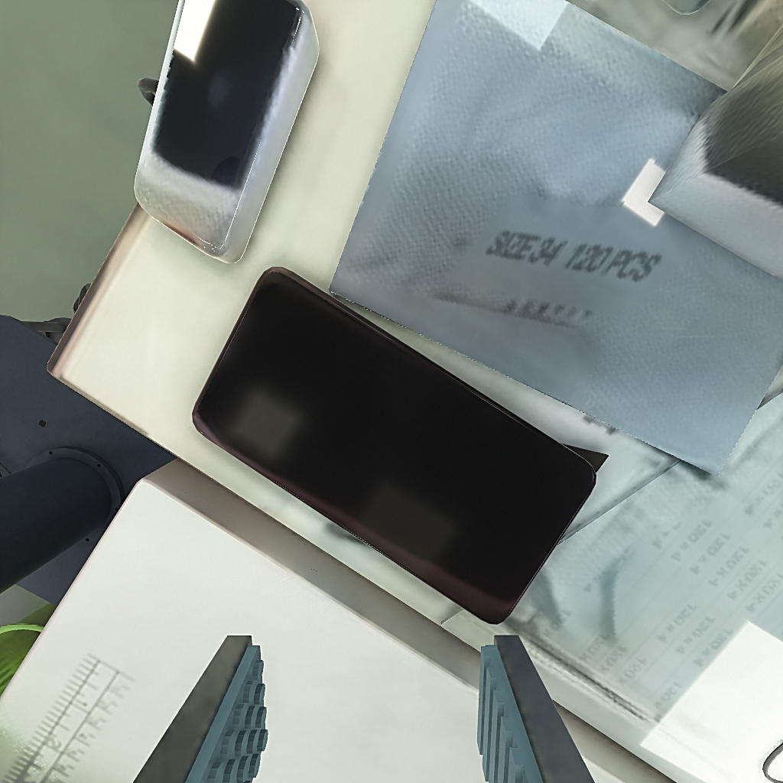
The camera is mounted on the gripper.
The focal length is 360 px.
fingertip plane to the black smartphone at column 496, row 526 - 0.07 meters
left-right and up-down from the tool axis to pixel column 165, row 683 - left: 0.09 meters, then down: 0.07 meters
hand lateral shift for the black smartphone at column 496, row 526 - right: 0.05 meters
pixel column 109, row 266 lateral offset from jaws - left: 0.11 meters
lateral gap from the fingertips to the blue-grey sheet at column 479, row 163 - right: 0.04 meters
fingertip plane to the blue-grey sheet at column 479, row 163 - 0.08 meters
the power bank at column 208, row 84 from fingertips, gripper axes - left: 0.05 meters, then up: 0.15 meters, then forward: 0.07 meters
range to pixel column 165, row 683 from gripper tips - 0.14 meters
